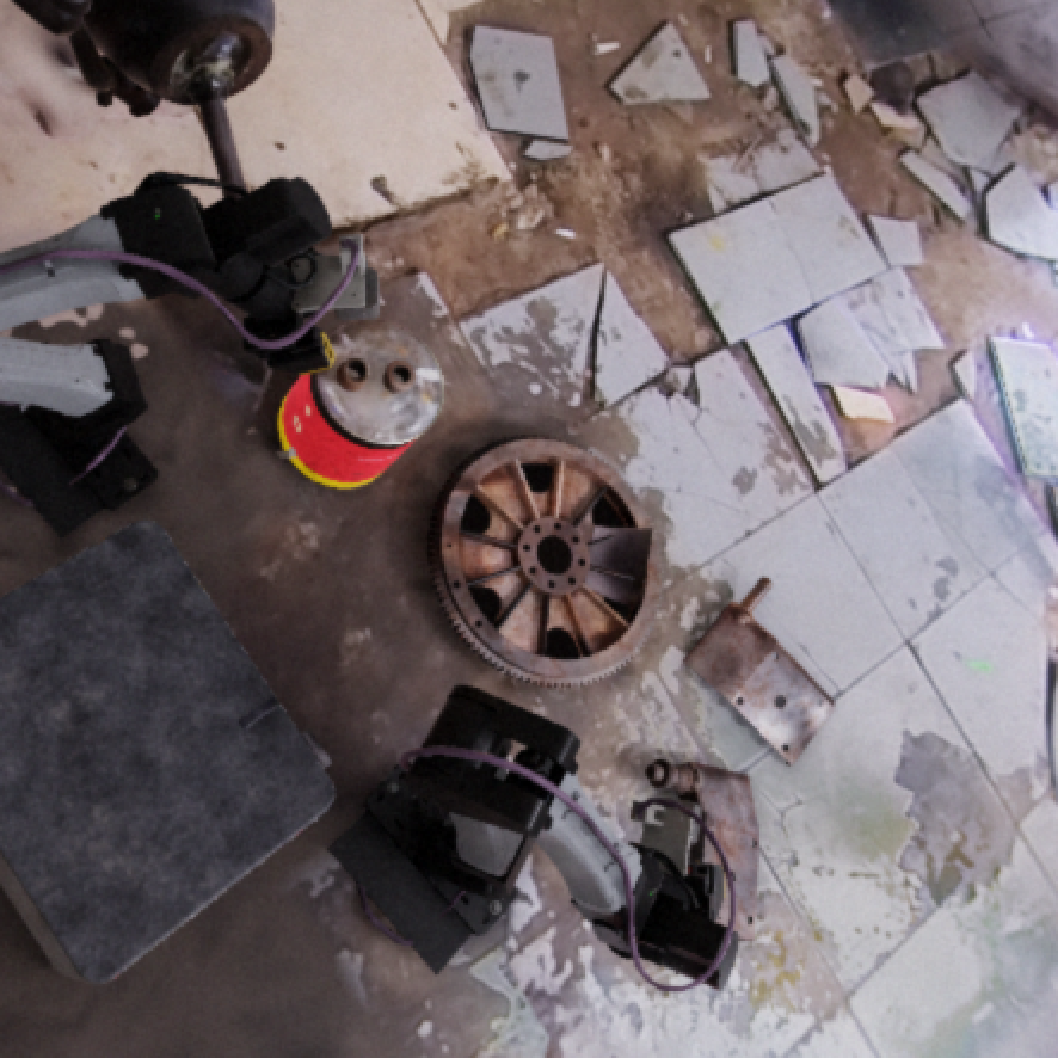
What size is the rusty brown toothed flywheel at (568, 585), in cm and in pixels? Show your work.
Real size ≈ 31.9 cm
Edges: (454, 471), (636, 654)
Size in pixels = √((636 - 454)² + (654 - 471)²) = 258 px
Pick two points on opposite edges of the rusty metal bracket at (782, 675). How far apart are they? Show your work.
Real size ≈ 20.0 cm
Edges: (719, 614), (826, 718)
Size in pixels = √((826 - 719)² + (718 - 614)²) = 149 px
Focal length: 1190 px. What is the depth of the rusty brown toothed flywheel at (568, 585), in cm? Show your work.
Distance = focal length × real size / size in pixels = 1190 × 31.9 / 258 = 147.1 cm
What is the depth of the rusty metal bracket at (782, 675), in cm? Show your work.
Distance = focal length × real size / size in pixels = 1190 × 20.0 / 149 = 159.7 cm
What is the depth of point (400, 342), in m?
1.349
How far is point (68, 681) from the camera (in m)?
1.025
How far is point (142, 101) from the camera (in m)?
1.270
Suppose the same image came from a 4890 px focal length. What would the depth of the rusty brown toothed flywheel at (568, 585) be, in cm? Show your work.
Distance = focal length × real size / size in pixels = 4890 × 31.9 / 258 = 604.6 cm
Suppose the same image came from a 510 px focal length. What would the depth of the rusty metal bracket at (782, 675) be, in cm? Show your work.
Distance = focal length × real size / size in pixels = 510 × 20.0 / 149 = 68.5 cm
